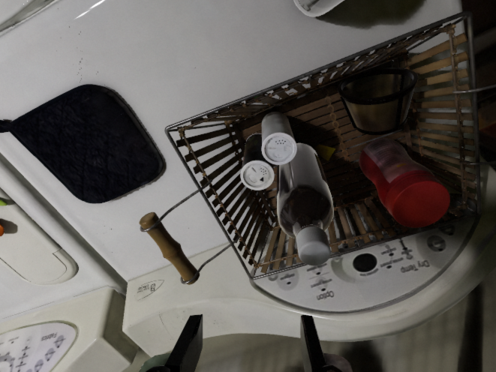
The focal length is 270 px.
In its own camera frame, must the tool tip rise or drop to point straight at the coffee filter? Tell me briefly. Up.
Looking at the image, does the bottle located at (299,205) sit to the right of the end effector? Yes
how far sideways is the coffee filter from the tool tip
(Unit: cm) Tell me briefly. Roughly 13.2 cm right.
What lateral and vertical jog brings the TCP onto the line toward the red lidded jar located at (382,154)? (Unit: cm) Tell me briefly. 16.2 cm right and 9.6 cm up in the tool frame.
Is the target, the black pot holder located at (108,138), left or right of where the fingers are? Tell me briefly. Left!
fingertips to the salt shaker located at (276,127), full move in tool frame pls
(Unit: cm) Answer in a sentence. The hand-frame displacement from the fingertips to the salt shaker located at (276,127) is 1.7 cm right, 12.8 cm up and 15.8 cm forward.
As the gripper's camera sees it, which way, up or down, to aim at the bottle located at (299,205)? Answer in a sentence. The answer is up.
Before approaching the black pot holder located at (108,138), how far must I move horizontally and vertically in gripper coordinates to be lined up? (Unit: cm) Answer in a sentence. Aligning the claw with the black pot holder located at (108,138) in the tool frame takes 22.1 cm left and 11.7 cm up.
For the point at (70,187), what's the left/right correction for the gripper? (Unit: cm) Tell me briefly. 30.4 cm left or so.
